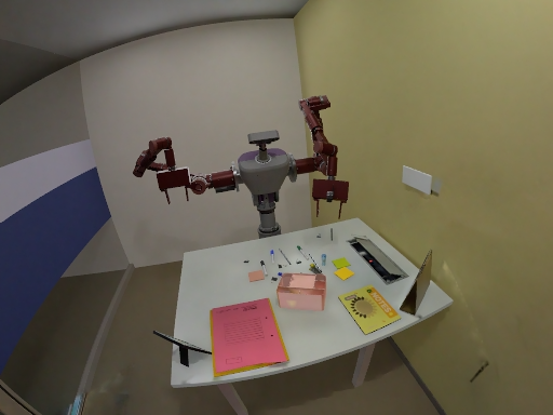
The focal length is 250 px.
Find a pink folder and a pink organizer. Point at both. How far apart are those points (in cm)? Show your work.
Pink folder: at (233, 345), depth ~ 81.0 cm
Pink organizer: at (291, 286), depth ~ 97.9 cm
Difference in the image plane ~ 28.8 cm
Depth difference = 97.9 - 81.0 = 16.9 cm
Total distance = sqrt(difference in the image plane**2 + depth difference**2) = sqrt(28.8**2 + 16.9**2) = 33.4 cm
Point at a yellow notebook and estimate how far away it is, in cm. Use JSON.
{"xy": [363, 308], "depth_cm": 91.2}
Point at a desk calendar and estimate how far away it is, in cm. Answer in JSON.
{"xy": [414, 293], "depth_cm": 93.4}
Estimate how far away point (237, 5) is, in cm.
154.7
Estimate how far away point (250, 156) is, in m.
1.341
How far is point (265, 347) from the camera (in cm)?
79.3
